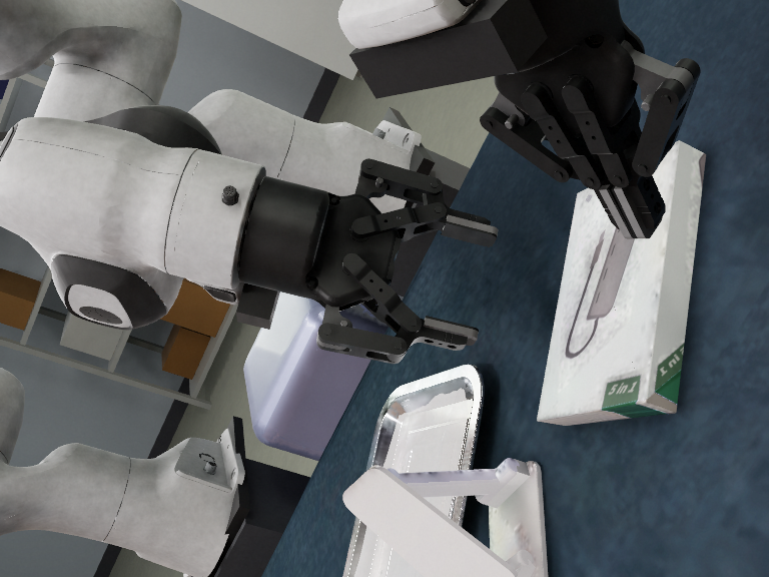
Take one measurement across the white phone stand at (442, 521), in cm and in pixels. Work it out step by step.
True size ~ 11.8 cm
Opposite edges: (367, 526), (544, 516)
Size in the image = sqrt((544 - 367)**2 + (526 - 516)**2) = 177 px
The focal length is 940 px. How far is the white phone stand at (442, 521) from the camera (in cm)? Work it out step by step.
Distance from the camera = focal length * true size / size in the image = 940 * 11.8 / 177 = 62.7 cm
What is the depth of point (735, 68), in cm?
59.8
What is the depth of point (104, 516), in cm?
115.8
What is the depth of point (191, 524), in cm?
119.0
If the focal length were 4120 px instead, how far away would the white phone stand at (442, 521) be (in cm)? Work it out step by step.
Distance from the camera = focal length * true size / size in the image = 4120 * 11.8 / 177 = 274.7 cm
